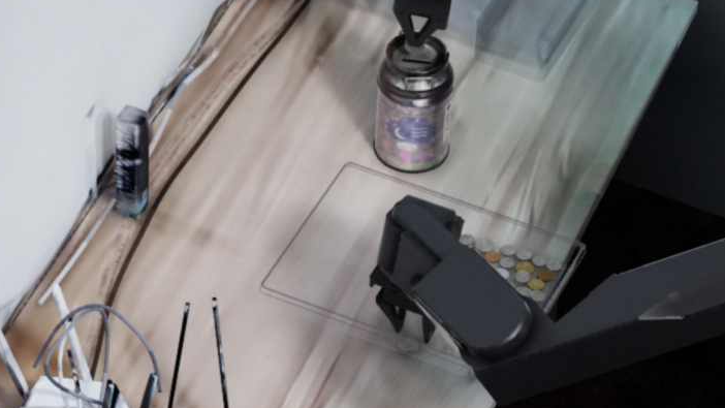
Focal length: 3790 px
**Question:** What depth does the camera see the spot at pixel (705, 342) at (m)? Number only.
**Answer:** 5.56

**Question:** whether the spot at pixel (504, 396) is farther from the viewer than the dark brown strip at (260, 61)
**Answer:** no

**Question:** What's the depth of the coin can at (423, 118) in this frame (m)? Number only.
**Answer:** 4.65

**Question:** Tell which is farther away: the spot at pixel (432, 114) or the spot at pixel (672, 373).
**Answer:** spot at pixel (672, 373)

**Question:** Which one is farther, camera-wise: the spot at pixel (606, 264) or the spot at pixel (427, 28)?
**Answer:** spot at pixel (606, 264)

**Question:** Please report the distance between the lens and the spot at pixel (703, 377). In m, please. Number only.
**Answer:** 5.51

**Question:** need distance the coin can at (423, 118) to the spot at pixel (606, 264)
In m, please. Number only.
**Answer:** 1.08

